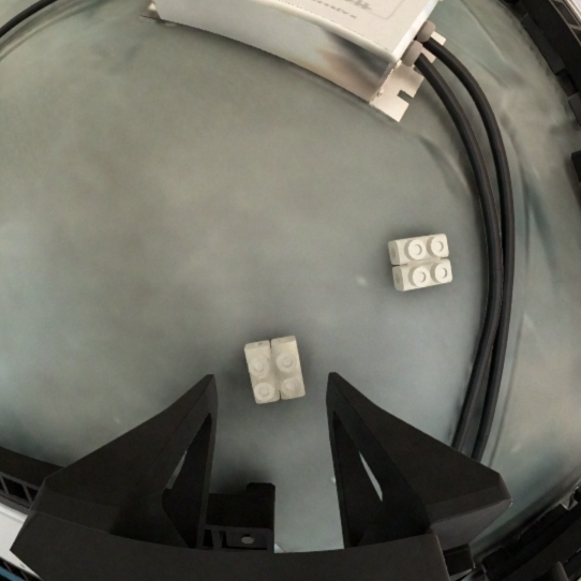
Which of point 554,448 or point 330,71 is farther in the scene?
point 554,448

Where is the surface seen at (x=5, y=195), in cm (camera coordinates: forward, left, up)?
(11.8, 15.8, 5.8)

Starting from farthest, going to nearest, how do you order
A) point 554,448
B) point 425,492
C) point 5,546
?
1. point 554,448
2. point 5,546
3. point 425,492

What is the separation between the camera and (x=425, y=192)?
5.09 inches

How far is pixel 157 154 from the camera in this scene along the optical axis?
0.122 metres

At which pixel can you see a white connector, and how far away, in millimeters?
(413, 252), 116 millimeters

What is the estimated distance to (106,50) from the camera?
0.115m

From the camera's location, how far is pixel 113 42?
0.115 meters

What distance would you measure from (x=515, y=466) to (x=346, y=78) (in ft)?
0.789

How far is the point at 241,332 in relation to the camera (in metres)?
0.130

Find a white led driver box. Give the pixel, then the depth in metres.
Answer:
(323,18), 0.086 metres

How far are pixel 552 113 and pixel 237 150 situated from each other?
20.2 centimetres

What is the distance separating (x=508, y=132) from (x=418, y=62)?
0.069 m

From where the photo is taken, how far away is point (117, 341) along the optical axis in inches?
5.01

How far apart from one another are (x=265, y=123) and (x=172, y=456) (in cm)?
12.9

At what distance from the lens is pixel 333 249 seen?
0.129 meters

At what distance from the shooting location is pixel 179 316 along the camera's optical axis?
0.128 m

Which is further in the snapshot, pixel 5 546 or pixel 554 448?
pixel 554 448

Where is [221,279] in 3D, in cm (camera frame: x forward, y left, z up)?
(12.8, 2.9, 0.5)
